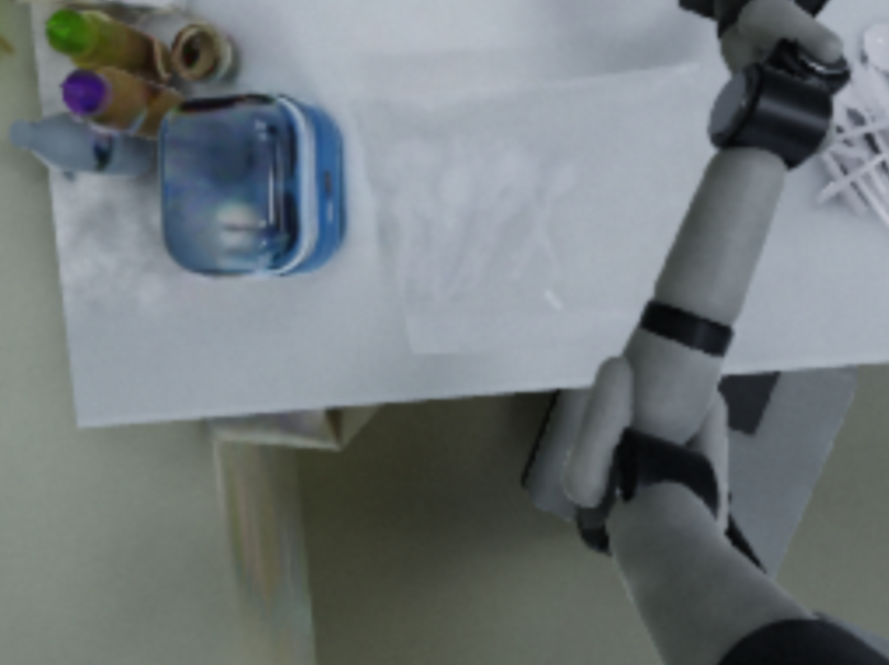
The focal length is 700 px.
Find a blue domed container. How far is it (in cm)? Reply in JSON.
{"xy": [243, 180], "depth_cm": 70.2}
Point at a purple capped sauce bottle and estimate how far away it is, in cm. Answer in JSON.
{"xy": [141, 103], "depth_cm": 76.0}
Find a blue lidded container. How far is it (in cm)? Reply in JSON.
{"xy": [323, 194], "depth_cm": 78.0}
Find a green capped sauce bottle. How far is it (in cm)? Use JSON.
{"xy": [120, 36], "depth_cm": 75.6}
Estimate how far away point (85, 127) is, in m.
0.753
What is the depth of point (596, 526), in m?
0.470
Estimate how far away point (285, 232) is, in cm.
71.3
